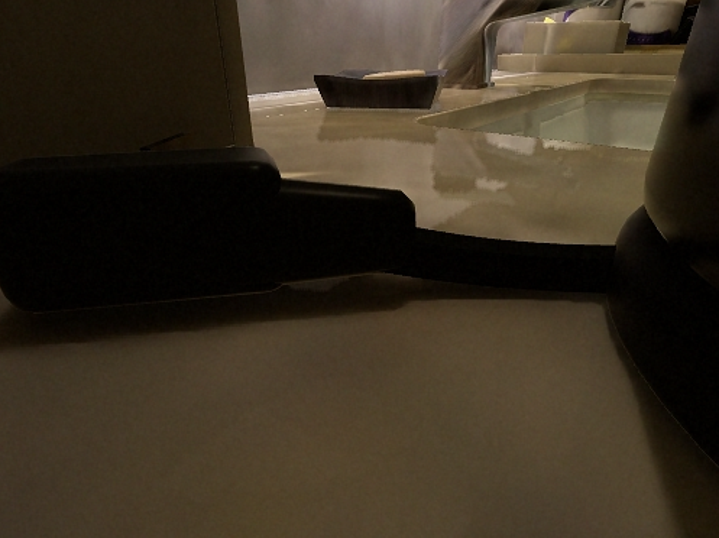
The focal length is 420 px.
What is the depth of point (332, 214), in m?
0.07
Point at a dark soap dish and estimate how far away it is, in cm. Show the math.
Location: (347, 96)
Edges: (318, 89), (441, 89)
Size in pixels = 441 − 318 = 123 px
Physical size ≈ 8.8 cm
Depth = focal length × physical size / size in pixels = 420 × 8.8 / 123 = 30.0 cm
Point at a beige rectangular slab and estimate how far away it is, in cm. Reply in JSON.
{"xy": [563, 65], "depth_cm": 68.9}
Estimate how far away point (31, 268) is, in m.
0.06
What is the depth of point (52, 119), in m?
0.10
